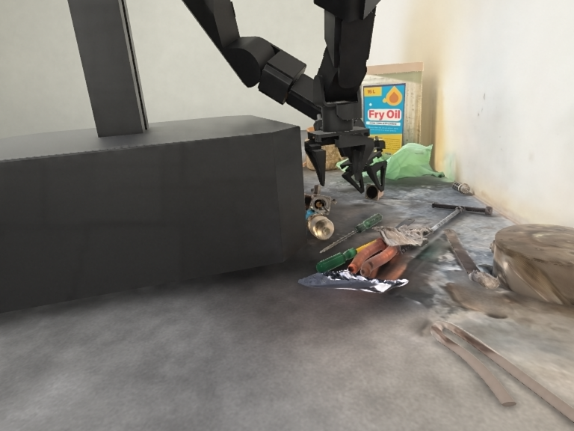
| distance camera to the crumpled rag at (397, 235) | 72.7 centimetres |
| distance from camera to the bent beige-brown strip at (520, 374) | 39.7 centimetres |
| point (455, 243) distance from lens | 73.3 centimetres |
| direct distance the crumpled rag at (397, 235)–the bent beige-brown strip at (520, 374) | 35.5 centimetres |
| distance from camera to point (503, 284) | 57.5 centimetres |
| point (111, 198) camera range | 52.7 centimetres |
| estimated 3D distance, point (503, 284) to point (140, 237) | 54.5 centimetres |
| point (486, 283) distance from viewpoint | 56.7 centimetres |
